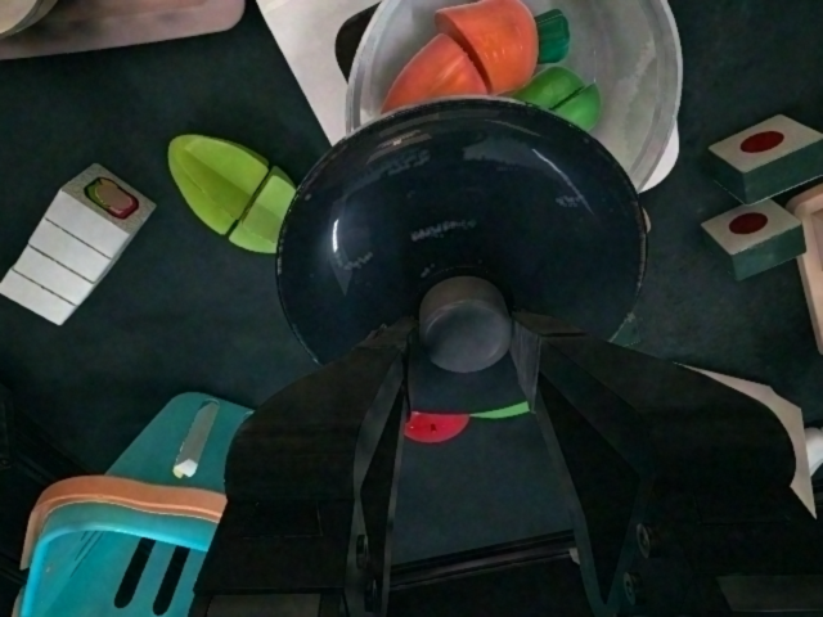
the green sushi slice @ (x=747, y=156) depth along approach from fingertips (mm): 131
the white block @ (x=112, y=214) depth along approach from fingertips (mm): 122
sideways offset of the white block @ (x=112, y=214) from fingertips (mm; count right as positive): -175
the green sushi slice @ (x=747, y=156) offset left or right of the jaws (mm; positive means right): 153
